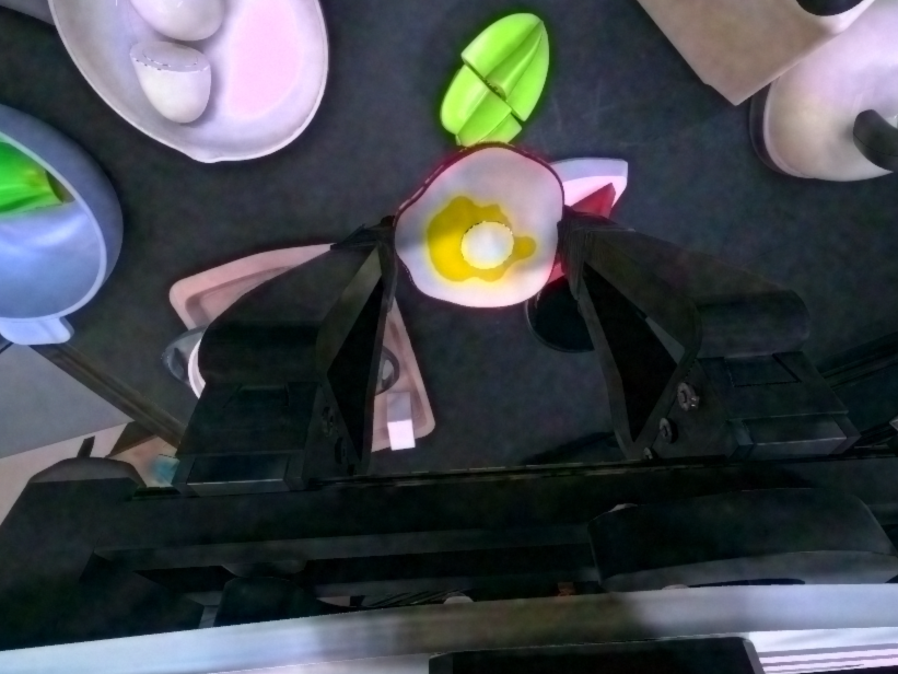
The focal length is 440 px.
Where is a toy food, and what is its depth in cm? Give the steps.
Position in the image: (506, 235)
Edge pixels: (458, 305), (499, 141)
Span in pixels = √((499 − 458)² + (305 − 141)²) = 169 px
True span ≈ 5.5 cm
Distance = focal length × true span / span in pixels = 440 × 5.5 / 169 = 14.3 cm
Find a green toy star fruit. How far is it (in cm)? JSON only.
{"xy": [512, 45], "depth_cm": 23.1}
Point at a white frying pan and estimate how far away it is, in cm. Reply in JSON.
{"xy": [260, 88], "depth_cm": 24.8}
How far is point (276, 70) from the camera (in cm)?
24.4
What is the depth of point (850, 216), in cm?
36.7
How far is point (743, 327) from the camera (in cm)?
7.5
